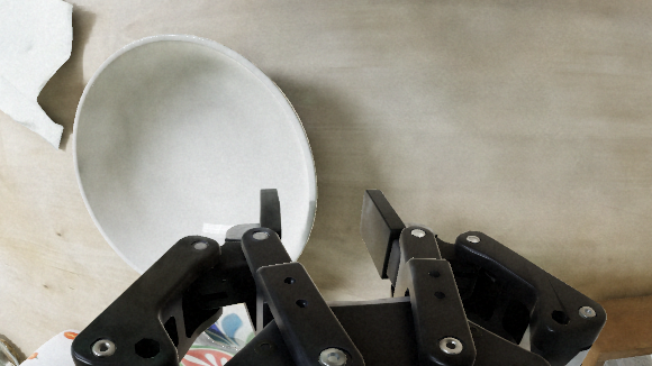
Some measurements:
how far left or right do the fingers have to go to be in line with pixel (x=540, y=170)
128 millimetres right.
how far left or right do the fingers have to go to be in line with pixel (x=187, y=2)
67 millimetres left.
how far left or right do the fingers have to go to be in line with pixel (x=64, y=350)
213 millimetres left.
What is the depth gap between the gripper fingertips and pixel (x=64, y=350), along the approach direction only?
93 millimetres along the approach axis.
find the forward offset of pixel (x=540, y=170) from the fingertips along the tool axis
16 millimetres or so.
Give me the range from the camera to pixel (x=187, y=2).
Depth: 226 millimetres.
